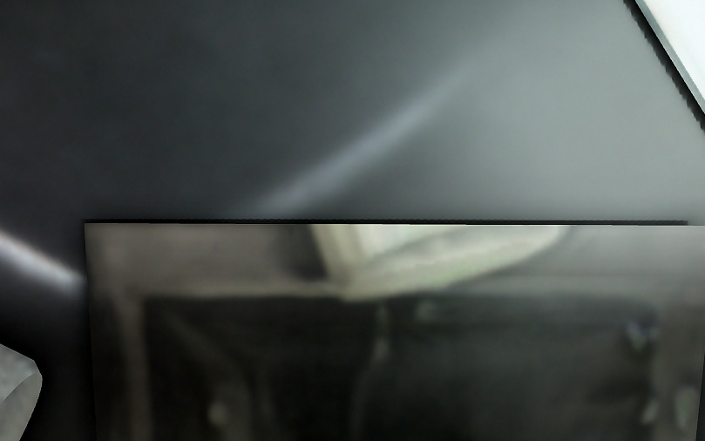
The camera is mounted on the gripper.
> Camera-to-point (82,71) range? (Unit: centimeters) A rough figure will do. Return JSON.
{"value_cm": 9}
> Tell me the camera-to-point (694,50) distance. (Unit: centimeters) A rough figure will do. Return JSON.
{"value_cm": 9}
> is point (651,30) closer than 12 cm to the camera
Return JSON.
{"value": true}
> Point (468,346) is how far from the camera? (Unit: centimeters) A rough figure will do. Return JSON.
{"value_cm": 9}
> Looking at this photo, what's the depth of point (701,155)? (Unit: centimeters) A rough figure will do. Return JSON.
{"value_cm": 10}
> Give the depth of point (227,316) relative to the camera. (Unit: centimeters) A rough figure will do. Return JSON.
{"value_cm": 9}
